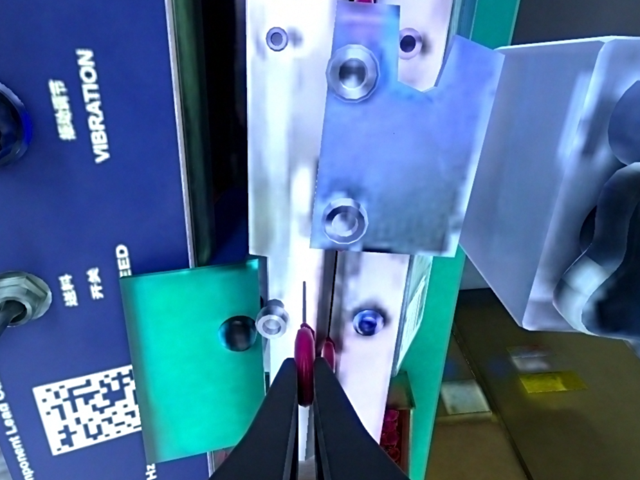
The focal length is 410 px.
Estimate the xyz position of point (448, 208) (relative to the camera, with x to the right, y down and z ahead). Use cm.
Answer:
(3.0, -0.7, 9.5)

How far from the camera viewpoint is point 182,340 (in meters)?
0.152

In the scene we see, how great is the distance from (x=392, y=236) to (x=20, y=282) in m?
0.113

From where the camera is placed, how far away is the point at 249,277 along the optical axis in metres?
0.149

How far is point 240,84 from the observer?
24.4 centimetres

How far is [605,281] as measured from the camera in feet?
0.176

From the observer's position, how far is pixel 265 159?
0.466ft

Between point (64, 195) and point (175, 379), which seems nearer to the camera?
point (64, 195)

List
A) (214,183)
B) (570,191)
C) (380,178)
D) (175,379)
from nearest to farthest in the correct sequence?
(570,191) < (380,178) < (175,379) < (214,183)

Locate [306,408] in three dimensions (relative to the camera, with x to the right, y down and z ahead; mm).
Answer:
(-6, 78, 188)

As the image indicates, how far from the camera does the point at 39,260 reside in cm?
12.7

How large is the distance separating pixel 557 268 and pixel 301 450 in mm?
168

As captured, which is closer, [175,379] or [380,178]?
[380,178]

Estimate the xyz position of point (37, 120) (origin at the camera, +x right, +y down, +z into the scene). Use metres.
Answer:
(-0.079, -0.033, 0.113)

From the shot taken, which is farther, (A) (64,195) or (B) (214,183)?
(B) (214,183)

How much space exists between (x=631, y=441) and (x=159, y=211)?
967 millimetres

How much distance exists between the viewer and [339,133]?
8.9cm

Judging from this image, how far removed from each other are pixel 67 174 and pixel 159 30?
0.165 feet

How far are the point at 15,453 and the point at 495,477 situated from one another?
0.804 meters

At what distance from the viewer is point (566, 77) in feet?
0.212

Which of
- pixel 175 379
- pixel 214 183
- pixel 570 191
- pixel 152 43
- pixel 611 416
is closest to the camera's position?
pixel 570 191

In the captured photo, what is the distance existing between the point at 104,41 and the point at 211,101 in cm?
12.1

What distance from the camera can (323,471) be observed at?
2.84 inches
